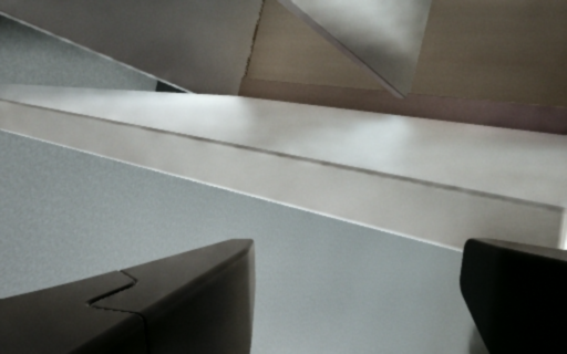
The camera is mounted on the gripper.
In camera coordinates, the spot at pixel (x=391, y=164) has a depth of 12.9 centimetres.
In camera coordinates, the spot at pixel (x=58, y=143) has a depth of 19.4 centimetres.
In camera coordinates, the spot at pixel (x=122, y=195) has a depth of 61.6 centimetres.
